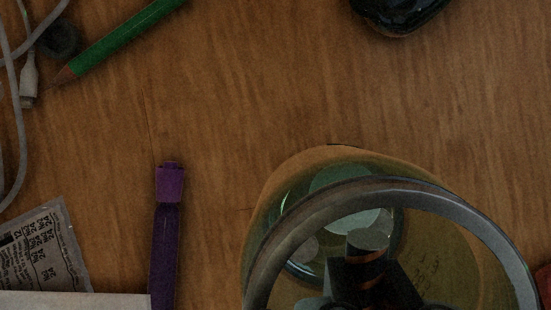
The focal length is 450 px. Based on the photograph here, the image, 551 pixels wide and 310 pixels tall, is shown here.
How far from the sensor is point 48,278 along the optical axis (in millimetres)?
295

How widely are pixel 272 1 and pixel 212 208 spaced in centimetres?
13.9

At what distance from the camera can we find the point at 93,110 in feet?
0.968

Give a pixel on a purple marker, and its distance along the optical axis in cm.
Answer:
[162,263], 28.2 cm

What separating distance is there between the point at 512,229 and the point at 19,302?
31.7 centimetres

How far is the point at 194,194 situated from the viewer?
0.298 metres

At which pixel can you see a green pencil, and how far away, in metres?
(72, 65), 0.282 metres

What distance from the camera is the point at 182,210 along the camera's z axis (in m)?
0.299

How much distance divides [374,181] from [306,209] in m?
0.022

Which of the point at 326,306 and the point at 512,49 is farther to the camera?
the point at 512,49

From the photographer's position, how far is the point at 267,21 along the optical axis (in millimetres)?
290

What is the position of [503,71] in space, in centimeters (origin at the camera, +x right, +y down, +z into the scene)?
(14.6, -5.3, 28.9)

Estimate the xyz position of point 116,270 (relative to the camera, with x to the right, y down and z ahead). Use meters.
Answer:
(-0.106, 0.077, 0.302)

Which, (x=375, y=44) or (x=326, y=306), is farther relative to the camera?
(x=375, y=44)

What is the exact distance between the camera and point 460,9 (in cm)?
28.7

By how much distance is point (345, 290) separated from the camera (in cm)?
13.6

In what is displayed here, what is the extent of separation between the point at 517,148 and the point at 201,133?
20.5cm

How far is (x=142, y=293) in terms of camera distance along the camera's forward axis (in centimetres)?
30.3
